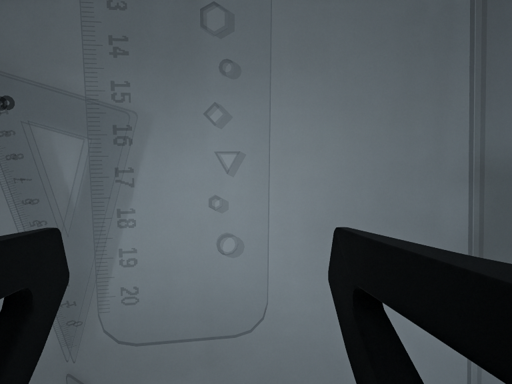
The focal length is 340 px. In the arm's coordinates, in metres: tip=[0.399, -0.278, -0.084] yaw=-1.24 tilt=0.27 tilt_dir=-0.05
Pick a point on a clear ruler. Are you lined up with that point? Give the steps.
Clear ruler: at (143, 184)
Where the gripper would land: (197, 243)
Offset right in the image ≈ -0.013 m
Offset up in the image ≈ 0.015 m
Image right, in the arm's axes = (cos(yaw), sin(yaw)) = (cos(-1.24), sin(-1.24)) = (0.325, -0.946)
Image up, in the arm's axes = (-sin(yaw), cos(yaw)) = (0.946, 0.325)
Move = offset right × image right + offset up × image up = -0.013 × (0.325, -0.946) + 0.015 × (0.946, 0.325) = (0.010, 0.017) m
New position = tip + move = (0.399, -0.278) + (0.010, 0.017) = (0.409, -0.261) m
Distance to move = √(0.010² + 0.017²) = 0.01972 m
Lined up (within 0.02 m)? 0.01972 < 0.02, so yes
